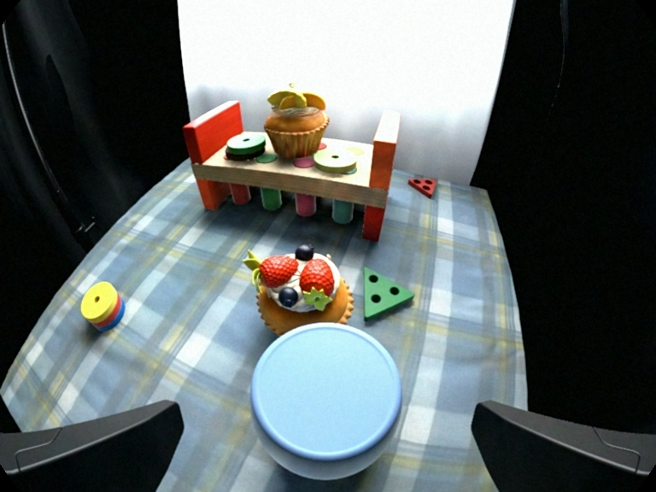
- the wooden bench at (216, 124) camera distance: 27.1 cm
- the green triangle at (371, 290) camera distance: 22.8 cm
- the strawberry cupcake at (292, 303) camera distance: 16.0 cm
